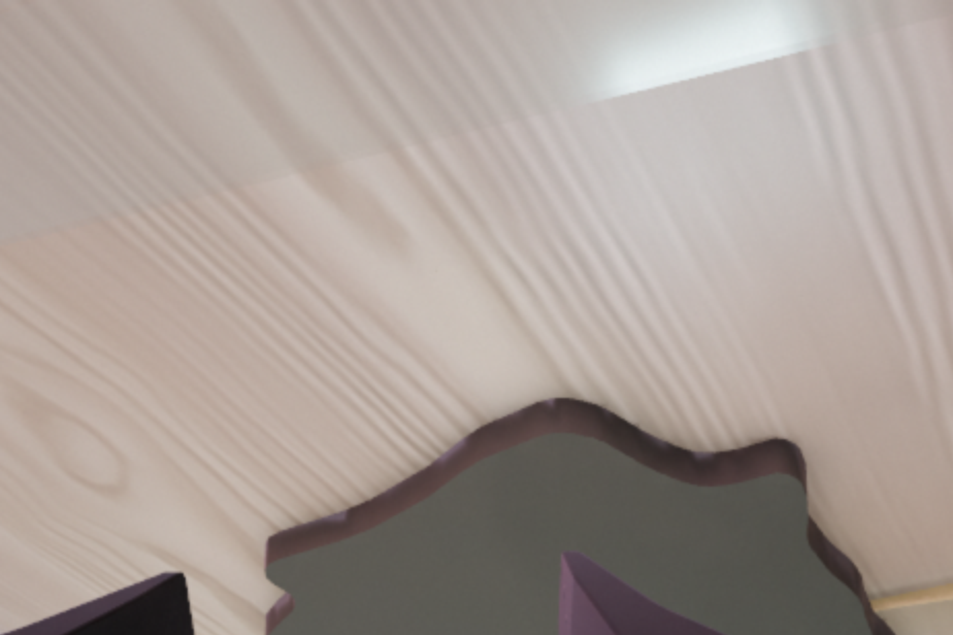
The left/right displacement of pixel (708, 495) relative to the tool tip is 86 mm to the right.
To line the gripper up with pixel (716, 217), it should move 74 mm to the right and 37 mm up.
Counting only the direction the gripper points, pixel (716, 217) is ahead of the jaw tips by 109 mm.
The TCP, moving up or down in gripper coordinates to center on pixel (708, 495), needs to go 54 mm down.
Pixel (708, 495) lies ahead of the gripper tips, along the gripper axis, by 133 mm.
